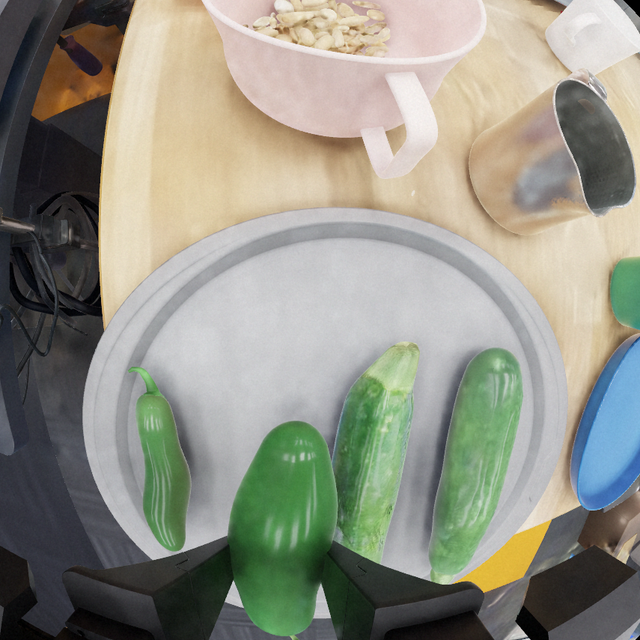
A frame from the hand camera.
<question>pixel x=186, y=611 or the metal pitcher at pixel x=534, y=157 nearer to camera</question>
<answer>pixel x=186, y=611</answer>
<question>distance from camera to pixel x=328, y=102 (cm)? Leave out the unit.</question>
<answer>11.5</answer>
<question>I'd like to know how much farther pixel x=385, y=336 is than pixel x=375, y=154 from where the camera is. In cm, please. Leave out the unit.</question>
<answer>4.0</answer>
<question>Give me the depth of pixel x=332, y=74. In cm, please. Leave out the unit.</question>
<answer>9.2</answer>
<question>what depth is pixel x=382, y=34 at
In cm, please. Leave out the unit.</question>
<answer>14.4</answer>
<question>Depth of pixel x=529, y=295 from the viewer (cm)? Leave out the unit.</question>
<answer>17.5</answer>
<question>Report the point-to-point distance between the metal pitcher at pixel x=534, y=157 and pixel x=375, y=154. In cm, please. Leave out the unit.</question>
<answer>8.0</answer>
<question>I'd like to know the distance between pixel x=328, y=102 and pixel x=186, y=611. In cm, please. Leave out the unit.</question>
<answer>18.9</answer>
